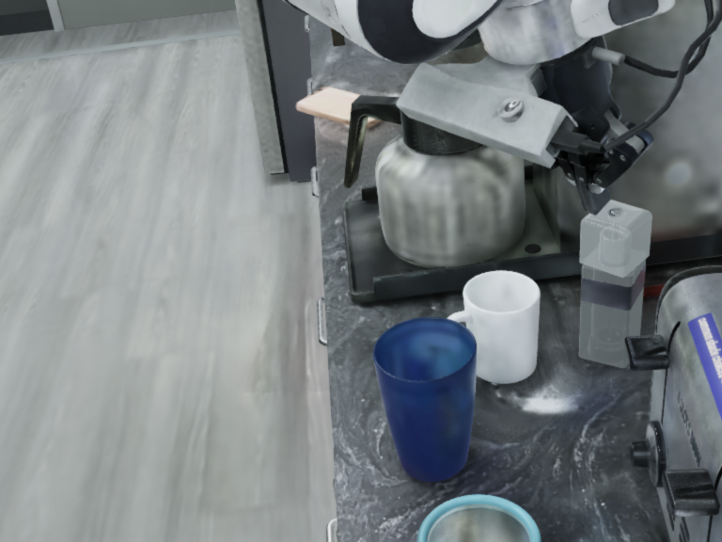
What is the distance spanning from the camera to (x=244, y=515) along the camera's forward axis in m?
2.018

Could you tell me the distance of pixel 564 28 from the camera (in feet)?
2.115

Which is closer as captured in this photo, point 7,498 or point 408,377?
point 408,377

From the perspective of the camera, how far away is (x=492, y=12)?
0.594 metres

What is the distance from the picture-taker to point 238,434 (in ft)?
7.309

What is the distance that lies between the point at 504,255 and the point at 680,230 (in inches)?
7.36

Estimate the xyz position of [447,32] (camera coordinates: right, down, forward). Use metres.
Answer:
(0.050, -0.140, 0.585)

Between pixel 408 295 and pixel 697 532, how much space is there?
0.471 meters

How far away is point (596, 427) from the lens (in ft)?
2.878

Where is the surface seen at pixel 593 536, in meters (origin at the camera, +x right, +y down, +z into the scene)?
(0.181, 0.206, 0.774)

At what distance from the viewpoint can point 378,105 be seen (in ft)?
3.600

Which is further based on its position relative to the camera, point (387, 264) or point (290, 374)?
point (290, 374)

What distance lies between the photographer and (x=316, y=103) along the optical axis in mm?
1528

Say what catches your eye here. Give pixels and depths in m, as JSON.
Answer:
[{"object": "dark blue cup", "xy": [442, 405], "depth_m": 0.781}, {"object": "white mug", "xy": [493, 314], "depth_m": 0.895}, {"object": "peach slab", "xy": [321, 104], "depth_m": 1.520}, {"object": "translucent rectangular container", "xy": [608, 294], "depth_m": 0.904}]

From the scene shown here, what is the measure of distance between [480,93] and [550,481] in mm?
347

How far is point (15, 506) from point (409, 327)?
155.0 cm

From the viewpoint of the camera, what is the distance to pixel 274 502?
203.9cm
